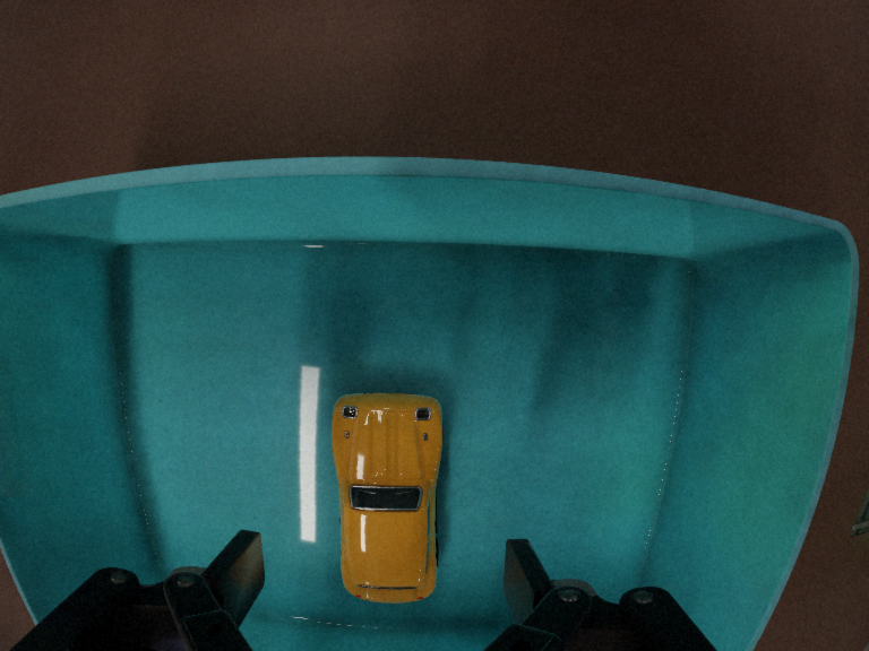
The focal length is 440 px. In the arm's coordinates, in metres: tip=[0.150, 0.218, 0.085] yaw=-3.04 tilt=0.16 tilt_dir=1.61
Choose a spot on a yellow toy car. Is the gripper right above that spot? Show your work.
Yellow toy car: pixel (380, 513)
Spot straight below the gripper: (389, 524)
Error right in the picture ≈ -0.004 m
Error up in the picture ≈ 0.004 m
Picture right, in the arm's axes = (cos(yaw), sin(yaw)) = (cos(-3.04), sin(-3.04)) = (-0.995, -0.101)
Picture up, in the arm's axes = (-sin(yaw), cos(yaw)) = (0.101, -0.995)
Move = error right · picture right + error up · picture up = -0.004 · (-0.995, -0.101) + 0.004 · (0.101, -0.995) = (0.004, -0.004) m
Goal = tip + move = (0.150, 0.218) + (0.004, -0.004) = (0.154, 0.214) m
Length of the move = √(0.004² + (-0.004)²) = 0.006 m
Lined up (within 0.02 m)? 0.006 < 0.02, so yes
